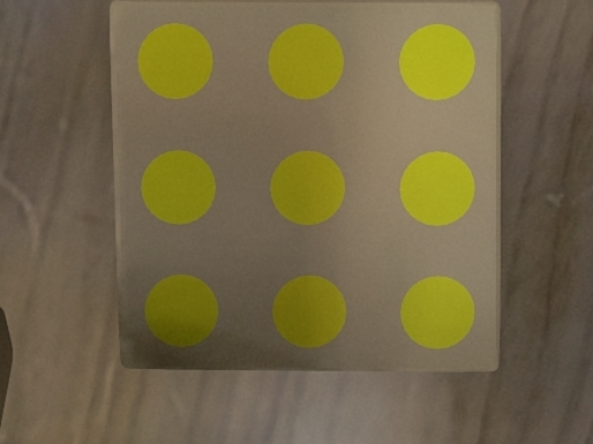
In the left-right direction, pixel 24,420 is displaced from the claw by 2 inches left.
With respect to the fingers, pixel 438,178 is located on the right.
